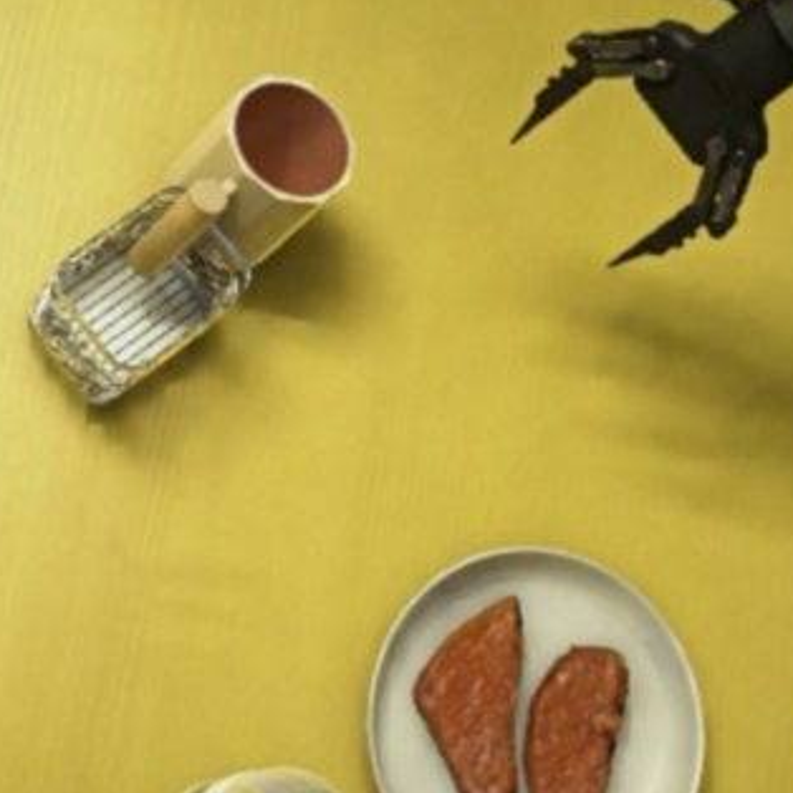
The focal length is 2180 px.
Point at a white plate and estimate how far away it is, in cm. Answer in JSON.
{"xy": [652, 786], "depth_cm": 134.3}
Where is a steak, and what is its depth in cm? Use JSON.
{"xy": [450, 708], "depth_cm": 130.6}
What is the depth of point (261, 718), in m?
1.288
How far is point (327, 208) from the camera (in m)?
1.385
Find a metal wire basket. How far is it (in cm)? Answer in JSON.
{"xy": [107, 327], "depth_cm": 131.1}
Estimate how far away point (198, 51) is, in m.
1.386
